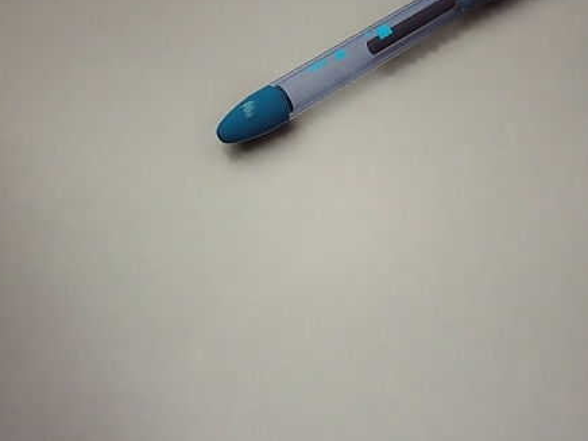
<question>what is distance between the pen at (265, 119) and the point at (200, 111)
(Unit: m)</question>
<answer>0.03 metres</answer>
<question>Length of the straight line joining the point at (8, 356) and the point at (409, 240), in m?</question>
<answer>0.09 metres</answer>
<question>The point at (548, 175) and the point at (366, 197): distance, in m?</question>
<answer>0.04 metres</answer>
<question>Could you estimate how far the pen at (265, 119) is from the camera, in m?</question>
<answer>0.18 metres</answer>
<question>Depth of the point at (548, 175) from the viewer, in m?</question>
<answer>0.16 metres</answer>
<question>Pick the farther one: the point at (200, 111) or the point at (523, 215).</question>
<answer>The point at (200, 111)</answer>
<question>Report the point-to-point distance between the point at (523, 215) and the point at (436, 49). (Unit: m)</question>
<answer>0.07 metres</answer>
